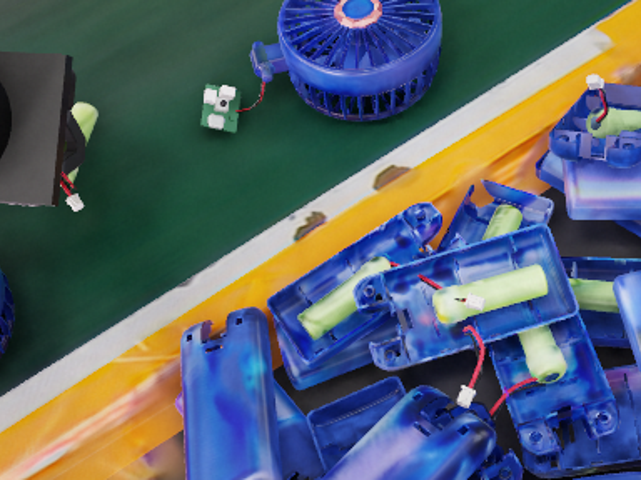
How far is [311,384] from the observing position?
1.474 feet

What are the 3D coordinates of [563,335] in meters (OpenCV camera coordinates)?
(0.108, 0.043, 0.433)

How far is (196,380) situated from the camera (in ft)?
1.423

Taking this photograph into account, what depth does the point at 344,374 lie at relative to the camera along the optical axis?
45.8cm

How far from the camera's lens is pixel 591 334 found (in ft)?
1.451

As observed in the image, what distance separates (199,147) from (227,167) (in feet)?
0.076

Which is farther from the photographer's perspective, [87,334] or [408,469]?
[87,334]

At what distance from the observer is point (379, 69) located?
1.615 feet

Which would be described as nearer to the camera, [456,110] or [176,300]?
[176,300]

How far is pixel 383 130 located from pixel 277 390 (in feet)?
0.535

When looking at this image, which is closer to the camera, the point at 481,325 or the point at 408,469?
the point at 408,469

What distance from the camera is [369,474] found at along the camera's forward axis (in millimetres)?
369

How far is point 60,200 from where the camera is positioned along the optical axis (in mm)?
535

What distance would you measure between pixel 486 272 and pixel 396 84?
0.405ft

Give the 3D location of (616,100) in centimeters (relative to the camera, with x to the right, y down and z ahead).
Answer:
(15.3, -7.2, 50.1)

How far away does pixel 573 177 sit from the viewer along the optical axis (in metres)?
0.445

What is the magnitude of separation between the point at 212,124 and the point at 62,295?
0.121 m
